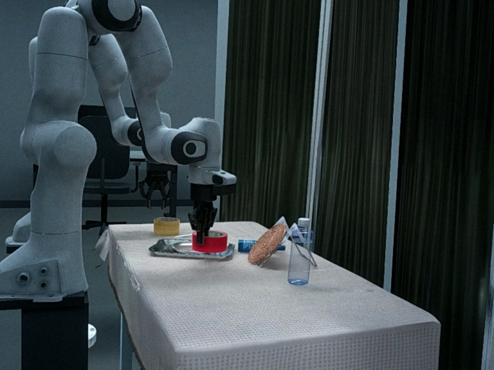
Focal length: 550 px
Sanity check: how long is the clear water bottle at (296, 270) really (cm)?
roughly 15 cm
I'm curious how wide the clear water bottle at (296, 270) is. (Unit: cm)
roughly 5 cm
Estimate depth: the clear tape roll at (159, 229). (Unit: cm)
roughly 195 cm
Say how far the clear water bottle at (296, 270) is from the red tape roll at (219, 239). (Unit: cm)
roughly 25 cm
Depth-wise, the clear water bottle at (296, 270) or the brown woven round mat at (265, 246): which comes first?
the clear water bottle
